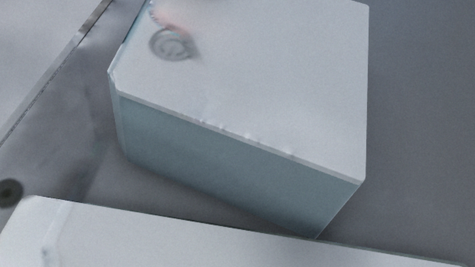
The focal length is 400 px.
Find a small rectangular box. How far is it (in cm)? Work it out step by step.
Position in the image: (236, 63)
Edge pixels: (135, 18), (366, 132)
Size in the image = √((366 - 135)² + (132 - 18)²) = 258 px
Real size ≈ 11.4 cm
Depth = focal length · real size / size in the image = 400 · 11.4 / 258 = 17.7 cm
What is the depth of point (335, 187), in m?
0.16
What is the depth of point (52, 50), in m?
0.54
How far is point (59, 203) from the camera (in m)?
0.18
